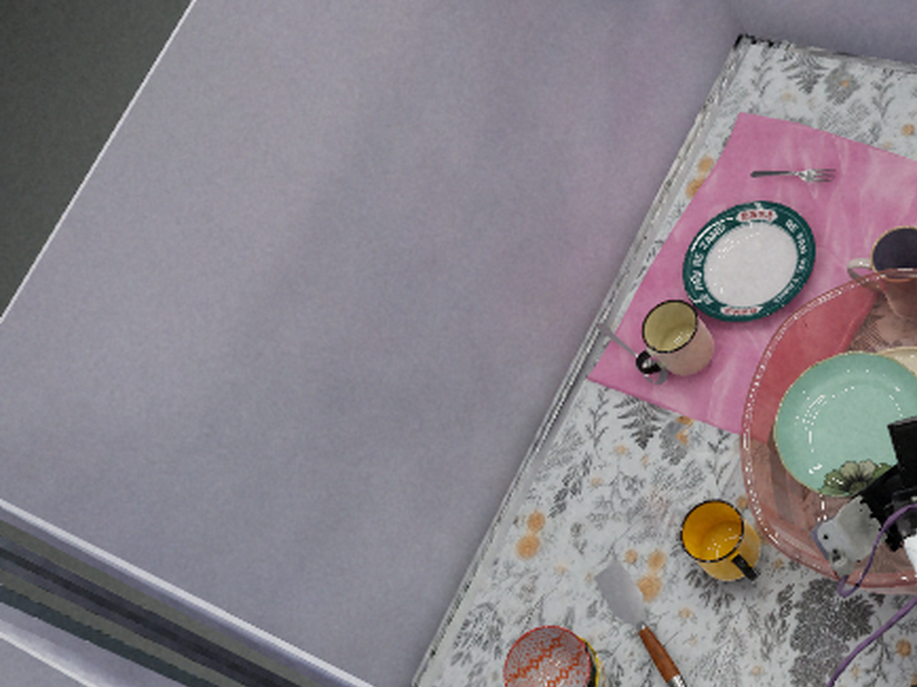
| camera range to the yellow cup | 7 feet |
